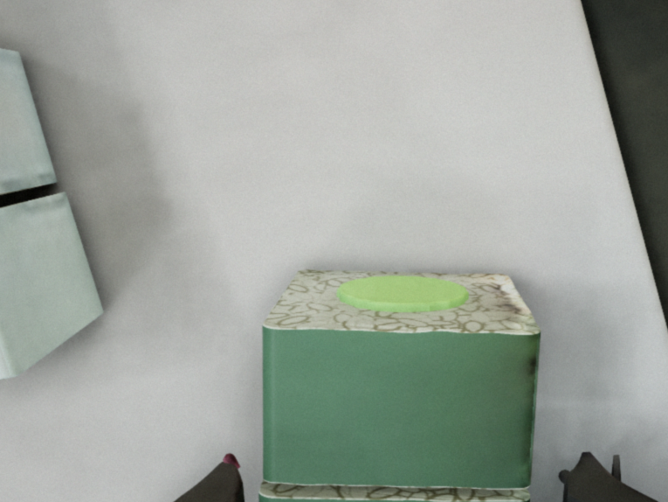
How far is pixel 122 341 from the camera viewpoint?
0.141 metres

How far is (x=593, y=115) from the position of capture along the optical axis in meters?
0.131

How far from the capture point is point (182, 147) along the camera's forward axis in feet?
0.443

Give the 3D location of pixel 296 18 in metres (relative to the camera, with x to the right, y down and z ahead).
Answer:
(-0.006, -0.037, 0.131)

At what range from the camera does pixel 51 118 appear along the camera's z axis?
0.444ft

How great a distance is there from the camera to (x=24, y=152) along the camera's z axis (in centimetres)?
12.5

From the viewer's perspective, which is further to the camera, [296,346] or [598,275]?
[598,275]

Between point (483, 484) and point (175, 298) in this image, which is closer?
point (483, 484)

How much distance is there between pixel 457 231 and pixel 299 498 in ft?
0.173

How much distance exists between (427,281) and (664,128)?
0.051 meters

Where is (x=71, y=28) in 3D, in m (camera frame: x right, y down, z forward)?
(-0.041, -0.035, 0.133)

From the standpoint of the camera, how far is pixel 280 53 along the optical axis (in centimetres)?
13.2

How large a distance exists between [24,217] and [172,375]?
0.126 feet

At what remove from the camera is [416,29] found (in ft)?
0.427

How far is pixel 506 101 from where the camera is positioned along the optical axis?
5.16 inches

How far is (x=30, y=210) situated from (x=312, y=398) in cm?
5.1
